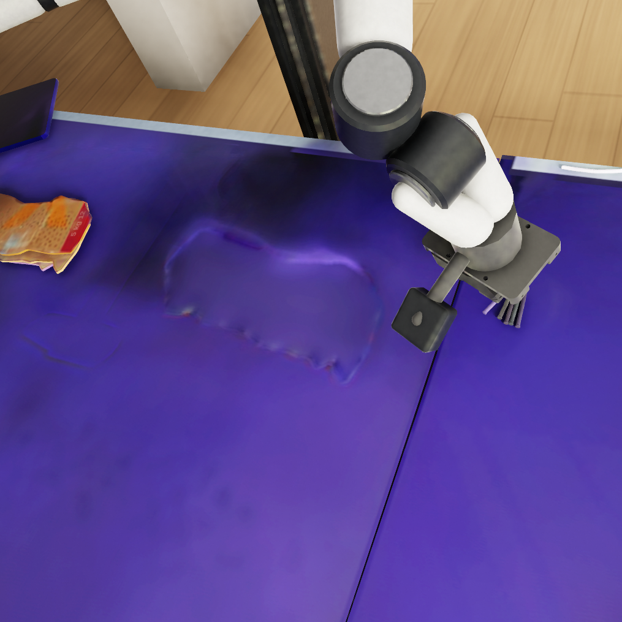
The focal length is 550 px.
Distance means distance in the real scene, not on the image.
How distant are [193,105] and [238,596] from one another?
2.060 metres

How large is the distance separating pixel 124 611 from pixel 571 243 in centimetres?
57.0

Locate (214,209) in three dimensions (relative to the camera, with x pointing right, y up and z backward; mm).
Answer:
(-130, 139, -752)

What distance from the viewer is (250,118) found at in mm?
2065

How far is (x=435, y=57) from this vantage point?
1.983m

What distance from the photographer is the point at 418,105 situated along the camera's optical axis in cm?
35.1

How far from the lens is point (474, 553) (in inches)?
17.93

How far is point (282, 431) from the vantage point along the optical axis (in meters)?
0.557

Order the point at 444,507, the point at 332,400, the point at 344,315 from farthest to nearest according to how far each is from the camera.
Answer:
the point at 344,315
the point at 332,400
the point at 444,507

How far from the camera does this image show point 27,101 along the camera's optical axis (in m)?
1.010

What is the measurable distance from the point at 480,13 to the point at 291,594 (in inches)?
86.64

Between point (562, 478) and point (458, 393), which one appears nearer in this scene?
point (562, 478)

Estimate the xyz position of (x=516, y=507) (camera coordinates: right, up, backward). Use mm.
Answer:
(176, -167, -464)

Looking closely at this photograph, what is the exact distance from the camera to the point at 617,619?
407mm

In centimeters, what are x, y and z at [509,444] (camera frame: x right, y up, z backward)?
(18.0, -12.1, -49.2)

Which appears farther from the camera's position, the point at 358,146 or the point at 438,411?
the point at 438,411

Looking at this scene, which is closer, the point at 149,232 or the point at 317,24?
the point at 149,232

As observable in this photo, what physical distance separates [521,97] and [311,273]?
1470 mm

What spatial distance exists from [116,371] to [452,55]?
1.814m

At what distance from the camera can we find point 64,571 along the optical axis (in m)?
0.542

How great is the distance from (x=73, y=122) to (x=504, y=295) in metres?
0.822

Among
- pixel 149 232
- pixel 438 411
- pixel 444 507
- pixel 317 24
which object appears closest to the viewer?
pixel 444 507

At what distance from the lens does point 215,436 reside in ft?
1.883
